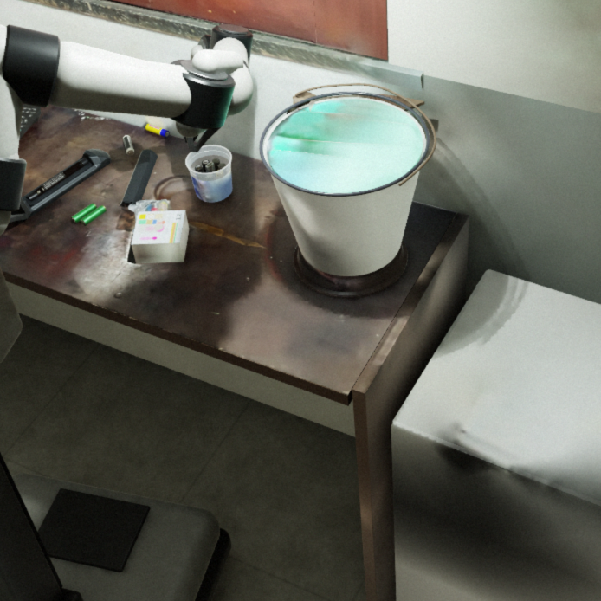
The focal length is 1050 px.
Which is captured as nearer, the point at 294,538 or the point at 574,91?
the point at 574,91

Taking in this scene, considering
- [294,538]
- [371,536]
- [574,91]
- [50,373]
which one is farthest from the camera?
[50,373]

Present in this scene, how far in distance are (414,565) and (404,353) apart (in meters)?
0.442

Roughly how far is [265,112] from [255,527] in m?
0.928

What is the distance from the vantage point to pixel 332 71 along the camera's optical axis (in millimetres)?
1714

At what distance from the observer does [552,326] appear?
1728 millimetres

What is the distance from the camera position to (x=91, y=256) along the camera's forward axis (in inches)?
70.33

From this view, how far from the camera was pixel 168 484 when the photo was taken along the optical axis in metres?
2.376

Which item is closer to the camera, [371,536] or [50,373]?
[371,536]

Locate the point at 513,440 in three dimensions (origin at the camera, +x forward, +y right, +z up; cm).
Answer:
(157.3, 32.0, -20.9)

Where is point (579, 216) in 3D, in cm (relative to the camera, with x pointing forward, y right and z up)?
(167.3, 44.7, 13.4)

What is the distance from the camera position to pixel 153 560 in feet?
6.640

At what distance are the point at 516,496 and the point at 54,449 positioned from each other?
1.275m

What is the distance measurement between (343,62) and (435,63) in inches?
6.17

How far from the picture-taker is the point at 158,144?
1.997 meters

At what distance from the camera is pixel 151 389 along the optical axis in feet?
8.457

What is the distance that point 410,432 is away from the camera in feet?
5.263
